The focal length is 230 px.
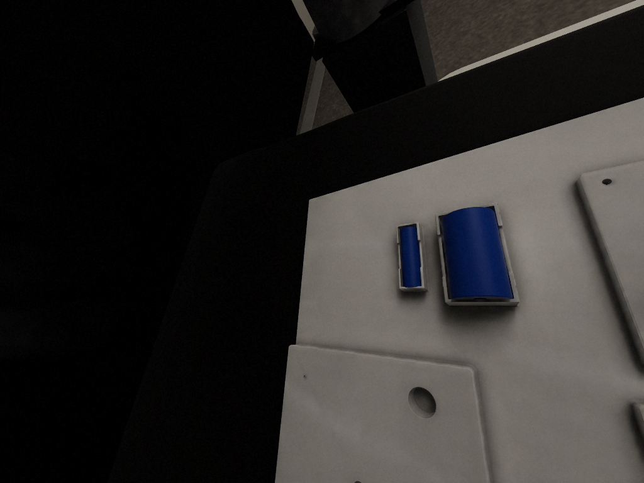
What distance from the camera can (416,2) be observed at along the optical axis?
0.379 meters

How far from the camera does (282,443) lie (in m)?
0.195

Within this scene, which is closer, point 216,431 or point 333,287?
point 333,287

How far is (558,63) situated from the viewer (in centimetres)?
18.7

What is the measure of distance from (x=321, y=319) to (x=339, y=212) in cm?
11.4

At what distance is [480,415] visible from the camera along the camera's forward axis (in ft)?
0.461

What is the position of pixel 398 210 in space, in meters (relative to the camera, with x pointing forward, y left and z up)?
(0.218, -0.072, 0.029)

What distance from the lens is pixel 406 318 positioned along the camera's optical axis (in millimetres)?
184

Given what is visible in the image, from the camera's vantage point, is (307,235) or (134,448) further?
(134,448)

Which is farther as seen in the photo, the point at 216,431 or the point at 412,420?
the point at 216,431

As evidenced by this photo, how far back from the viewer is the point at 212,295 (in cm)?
35.5

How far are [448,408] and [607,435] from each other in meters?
0.070

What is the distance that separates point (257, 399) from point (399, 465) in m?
0.157

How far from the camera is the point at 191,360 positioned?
1.096 feet

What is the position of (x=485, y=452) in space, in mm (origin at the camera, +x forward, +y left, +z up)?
(133, -94, -121)

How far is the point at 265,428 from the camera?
9.11 inches

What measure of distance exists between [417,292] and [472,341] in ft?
0.153
